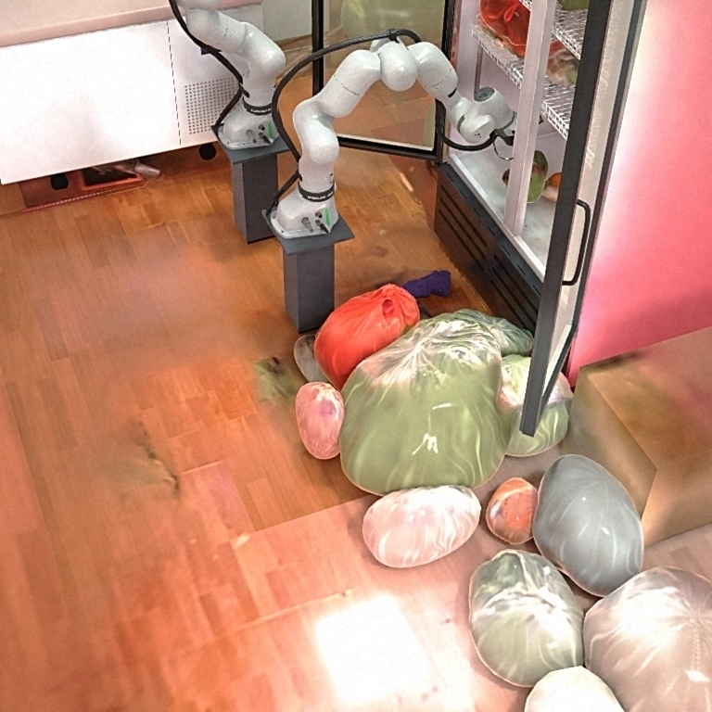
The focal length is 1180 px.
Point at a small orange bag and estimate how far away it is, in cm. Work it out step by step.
Position in the image: (521, 497)
Endpoints: (507, 541), (516, 477)
Apparent size = √((516 - 507)² + (541 - 477)²) = 65 px
Real size ≈ 19.9 cm
Depth = focal length · real size / apparent size = 1180 · 19.9 / 65 = 361.3 cm
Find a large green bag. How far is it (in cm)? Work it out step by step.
Position in the image: (438, 372)
Endpoints: (344, 410), (519, 397)
Apparent size = √((519 - 344)² + (410 - 397)²) = 175 px
Real size ≈ 53.2 cm
Depth = focal length · real size / apparent size = 1180 · 53.2 / 175 = 358.7 cm
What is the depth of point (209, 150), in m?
4.825
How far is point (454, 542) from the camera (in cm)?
343.2
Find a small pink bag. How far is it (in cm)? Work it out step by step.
Position in the image: (314, 401)
Endpoints: (320, 381), (320, 458)
Apparent size = 458 - 381 = 77 px
Real size ≈ 25.3 cm
Depth = focal length · real size / apparent size = 1180 · 25.3 / 77 = 387.7 cm
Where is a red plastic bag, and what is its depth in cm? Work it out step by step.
Position in the image: (338, 358)
Endpoints: (319, 367), (405, 290)
Apparent size = √((405 - 319)² + (367 - 290)²) = 115 px
Real size ≈ 37.1 cm
Depth = focal length · real size / apparent size = 1180 · 37.1 / 115 = 380.7 cm
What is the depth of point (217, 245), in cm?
448.3
